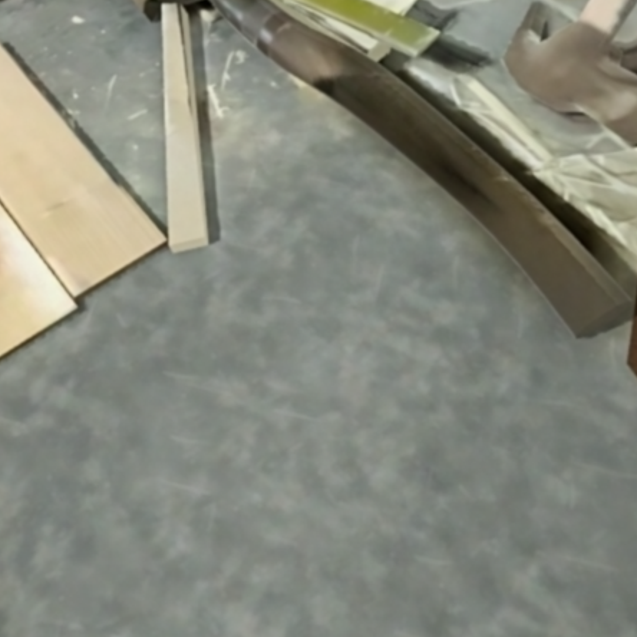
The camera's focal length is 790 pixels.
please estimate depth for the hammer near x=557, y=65 It's about 563 millimetres away.
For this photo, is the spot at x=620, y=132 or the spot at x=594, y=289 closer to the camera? The spot at x=594, y=289 is nearer.
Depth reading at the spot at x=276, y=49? The depth is 555 millimetres.
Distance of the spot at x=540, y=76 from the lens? That's 565 millimetres.
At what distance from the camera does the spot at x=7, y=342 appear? Maybe 445 millimetres.
